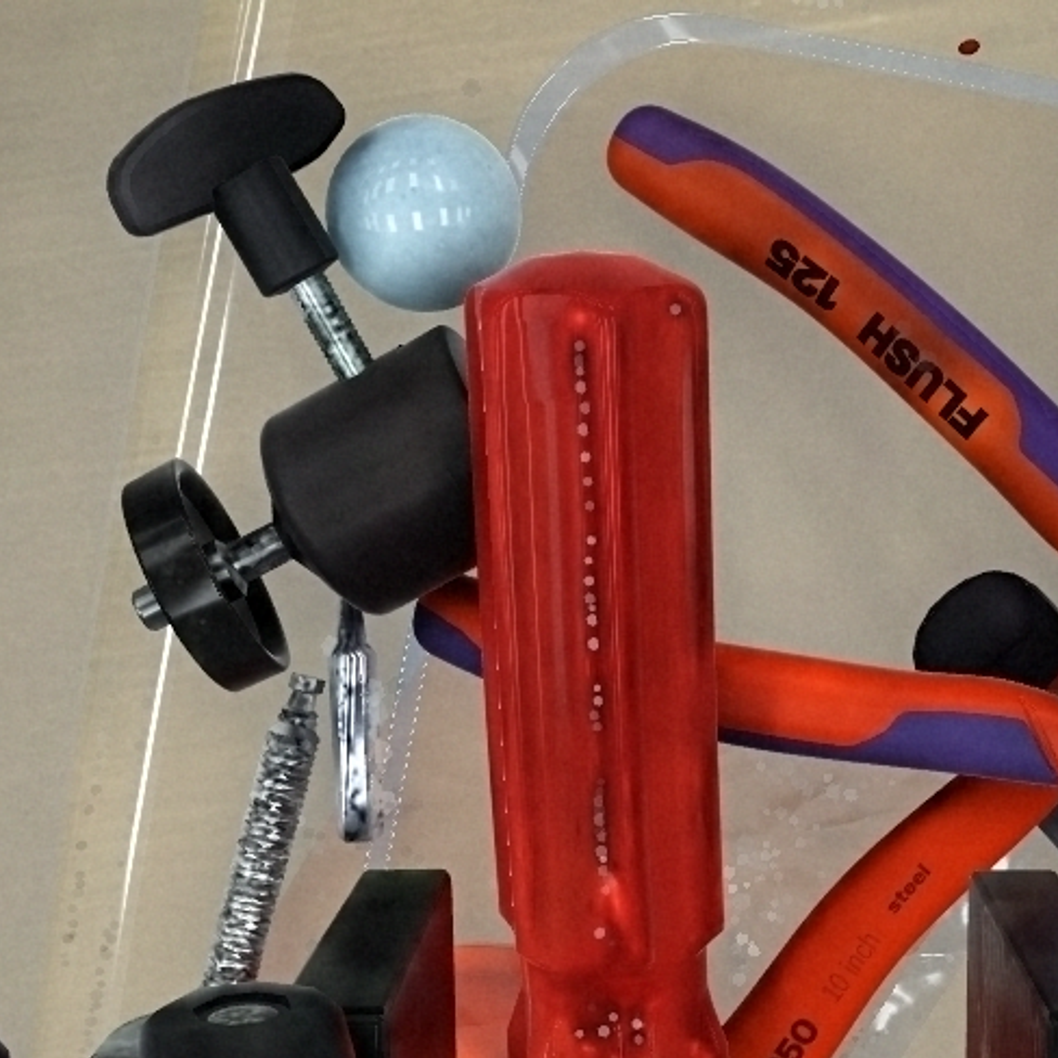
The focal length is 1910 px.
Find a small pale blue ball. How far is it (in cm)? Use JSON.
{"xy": [384, 204], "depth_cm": 22.8}
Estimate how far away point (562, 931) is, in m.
0.223
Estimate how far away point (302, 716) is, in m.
0.254
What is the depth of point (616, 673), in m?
0.212
